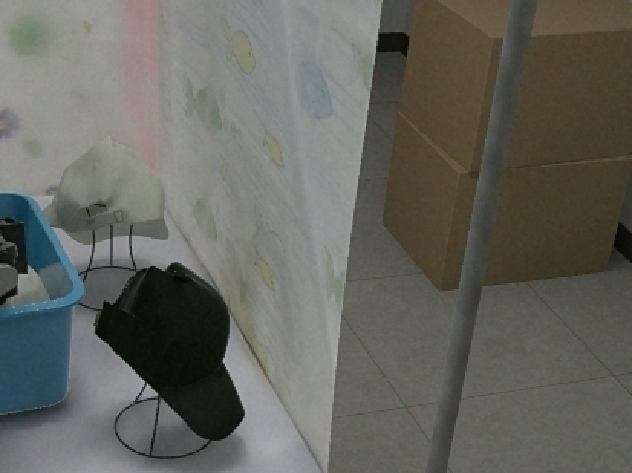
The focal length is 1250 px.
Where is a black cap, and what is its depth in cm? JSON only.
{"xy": [149, 320], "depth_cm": 157.3}
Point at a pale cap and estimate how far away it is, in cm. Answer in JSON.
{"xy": [100, 184], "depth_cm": 181.0}
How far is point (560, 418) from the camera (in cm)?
310.4
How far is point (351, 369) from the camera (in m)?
3.198
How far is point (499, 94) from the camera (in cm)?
118.0
